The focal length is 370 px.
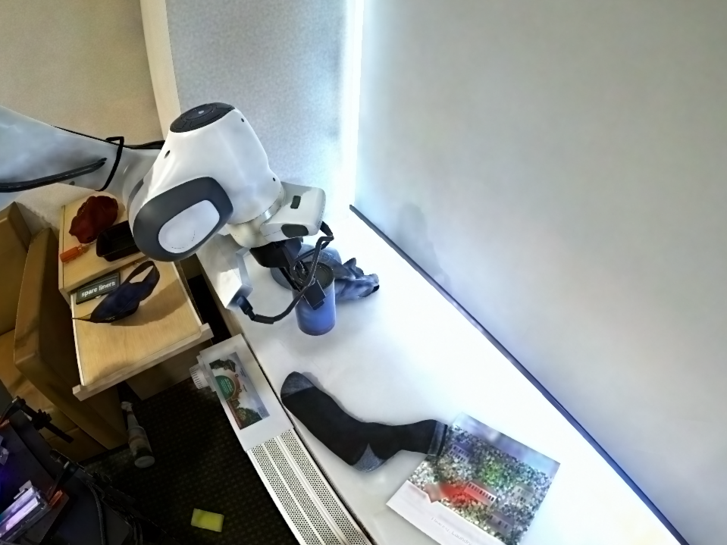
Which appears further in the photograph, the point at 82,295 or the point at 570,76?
the point at 82,295

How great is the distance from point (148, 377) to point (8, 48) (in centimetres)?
135.3

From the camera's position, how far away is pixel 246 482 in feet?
3.803

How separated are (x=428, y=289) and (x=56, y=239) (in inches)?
56.76

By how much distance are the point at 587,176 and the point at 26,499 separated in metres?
1.048

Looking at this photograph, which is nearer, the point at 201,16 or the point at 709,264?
the point at 709,264

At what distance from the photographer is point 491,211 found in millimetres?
585

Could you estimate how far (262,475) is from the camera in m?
0.661

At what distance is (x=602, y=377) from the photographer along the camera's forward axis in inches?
19.03

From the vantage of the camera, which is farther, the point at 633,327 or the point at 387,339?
the point at 387,339

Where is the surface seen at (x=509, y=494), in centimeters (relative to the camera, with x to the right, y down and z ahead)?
(24.3, 36.8, 50.0)

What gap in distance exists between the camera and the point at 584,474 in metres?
0.516

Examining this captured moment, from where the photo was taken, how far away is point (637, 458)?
1.451ft

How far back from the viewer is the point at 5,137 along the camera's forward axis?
0.187 metres

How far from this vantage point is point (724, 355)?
0.292 meters

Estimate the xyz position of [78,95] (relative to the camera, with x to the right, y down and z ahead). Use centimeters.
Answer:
(-102.2, -64.3, 93.1)

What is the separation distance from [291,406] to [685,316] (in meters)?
0.619
